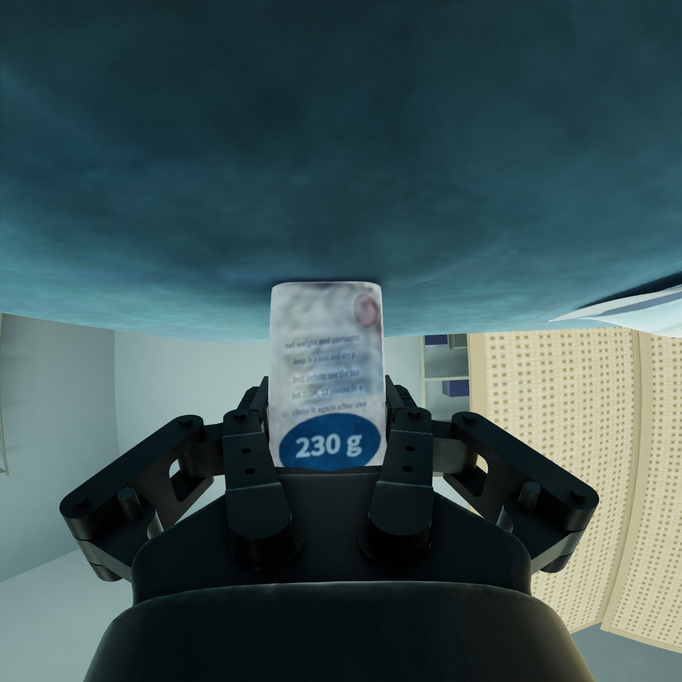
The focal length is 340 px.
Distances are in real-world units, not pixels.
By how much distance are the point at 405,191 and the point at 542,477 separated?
77 millimetres

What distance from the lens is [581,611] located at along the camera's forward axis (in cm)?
63.5

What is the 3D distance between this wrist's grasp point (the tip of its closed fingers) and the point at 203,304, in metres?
0.077

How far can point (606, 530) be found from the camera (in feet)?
2.116

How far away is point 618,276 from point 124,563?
0.193m

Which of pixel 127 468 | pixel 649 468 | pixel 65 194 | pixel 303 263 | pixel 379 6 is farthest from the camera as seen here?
pixel 649 468

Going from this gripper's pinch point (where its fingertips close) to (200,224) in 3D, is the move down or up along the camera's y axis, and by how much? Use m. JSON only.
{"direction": "up", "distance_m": 0.053}

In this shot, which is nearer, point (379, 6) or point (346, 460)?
point (379, 6)

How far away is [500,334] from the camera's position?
656 millimetres

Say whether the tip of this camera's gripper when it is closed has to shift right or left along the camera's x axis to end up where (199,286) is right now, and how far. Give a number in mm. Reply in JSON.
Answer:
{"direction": "left", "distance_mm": 50}

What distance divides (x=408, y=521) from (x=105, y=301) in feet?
0.519

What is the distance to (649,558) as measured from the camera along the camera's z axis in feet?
1.767

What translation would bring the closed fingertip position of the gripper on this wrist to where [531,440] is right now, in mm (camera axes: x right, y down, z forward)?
(423, 192, 500)

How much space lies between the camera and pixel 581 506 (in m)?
0.061

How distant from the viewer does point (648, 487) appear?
0.596m

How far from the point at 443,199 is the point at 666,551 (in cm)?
113.0

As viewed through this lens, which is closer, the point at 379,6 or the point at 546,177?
the point at 379,6

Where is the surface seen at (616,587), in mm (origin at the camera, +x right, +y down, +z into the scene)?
(824, 738, 598)

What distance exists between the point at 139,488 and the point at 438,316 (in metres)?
0.206

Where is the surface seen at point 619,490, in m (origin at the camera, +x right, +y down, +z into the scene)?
(0.751, 0.404, 0.649)

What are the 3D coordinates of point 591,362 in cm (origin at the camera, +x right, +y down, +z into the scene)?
(59.0, 5.1, 66.0)

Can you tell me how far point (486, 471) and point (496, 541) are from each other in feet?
2.286

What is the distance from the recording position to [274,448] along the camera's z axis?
4.71 inches

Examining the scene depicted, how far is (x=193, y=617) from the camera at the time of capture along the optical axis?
2.2cm

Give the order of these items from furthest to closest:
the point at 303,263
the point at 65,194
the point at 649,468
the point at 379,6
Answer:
1. the point at 649,468
2. the point at 303,263
3. the point at 65,194
4. the point at 379,6

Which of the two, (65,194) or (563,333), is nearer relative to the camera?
(65,194)

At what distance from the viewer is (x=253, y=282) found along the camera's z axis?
0.126m
